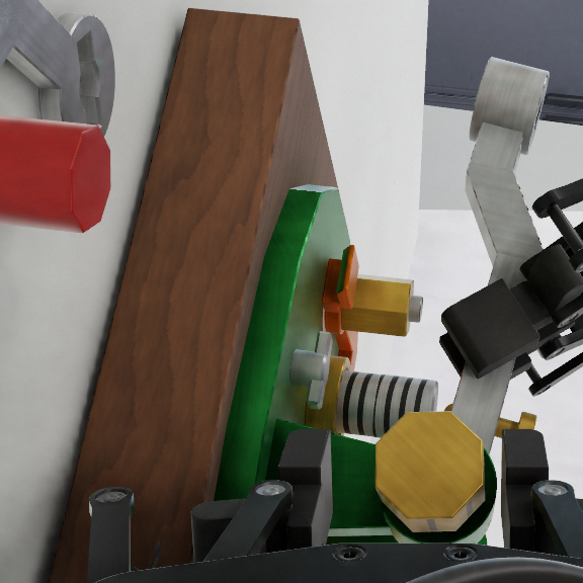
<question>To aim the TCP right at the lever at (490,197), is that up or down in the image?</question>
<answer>up</answer>
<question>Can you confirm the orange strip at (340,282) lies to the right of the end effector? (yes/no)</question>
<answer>No.</answer>
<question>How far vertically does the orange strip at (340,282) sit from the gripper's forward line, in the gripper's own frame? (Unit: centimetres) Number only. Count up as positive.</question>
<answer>2.2</answer>
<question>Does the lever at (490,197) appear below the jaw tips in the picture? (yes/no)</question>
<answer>No.</answer>
